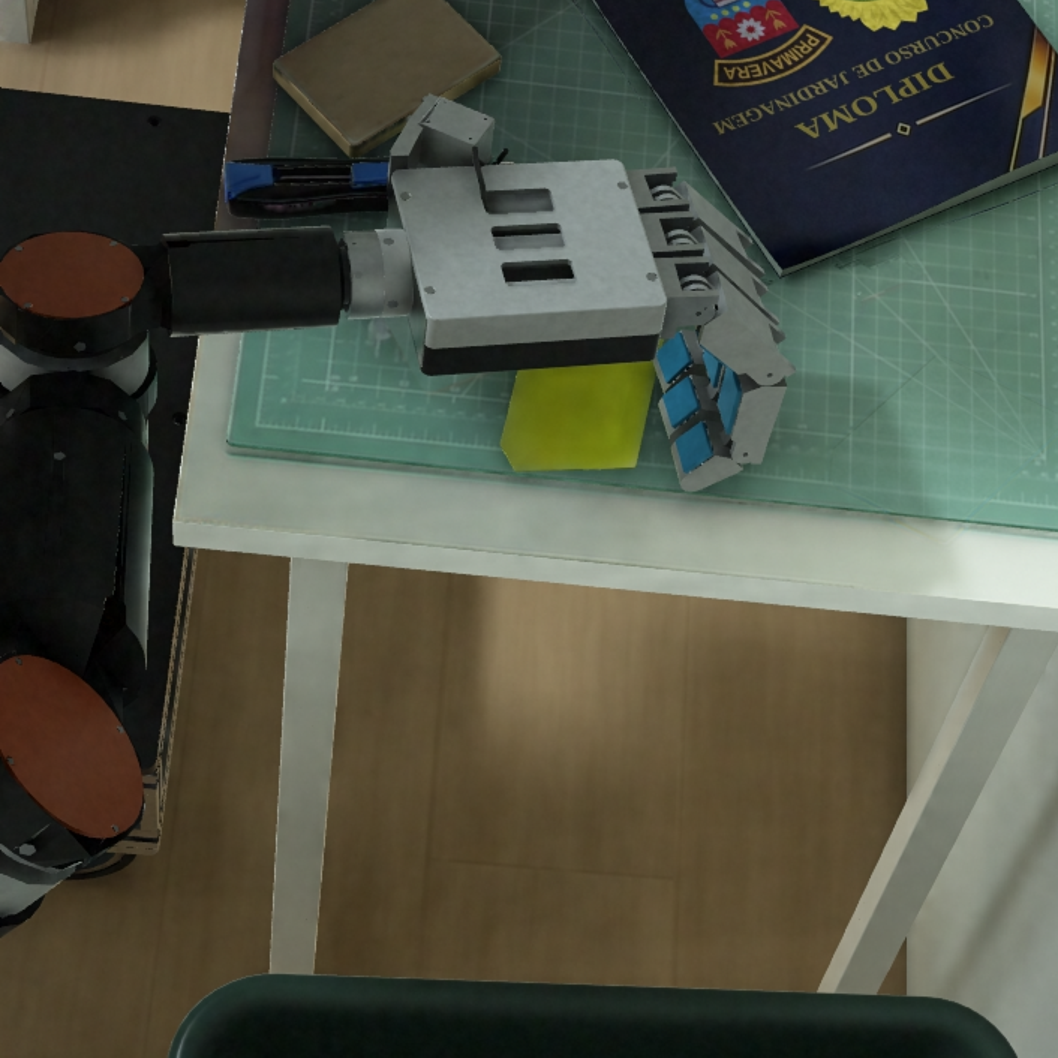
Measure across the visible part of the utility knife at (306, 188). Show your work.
Physical span ≈ 3.2 cm
Edges: (306, 157), (307, 217)
Span in the image = √((307 - 306)² + (217 - 157)²) = 60 px
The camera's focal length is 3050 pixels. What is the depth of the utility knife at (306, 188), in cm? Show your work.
Depth = focal length · physical span / span in the image = 3050 · 3.2 / 60 = 162.7 cm
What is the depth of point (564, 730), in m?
2.381
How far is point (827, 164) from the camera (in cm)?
166.3
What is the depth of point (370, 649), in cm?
239.0
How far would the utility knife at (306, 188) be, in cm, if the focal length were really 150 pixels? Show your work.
Depth = focal length · physical span / span in the image = 150 · 3.2 / 60 = 8.0 cm
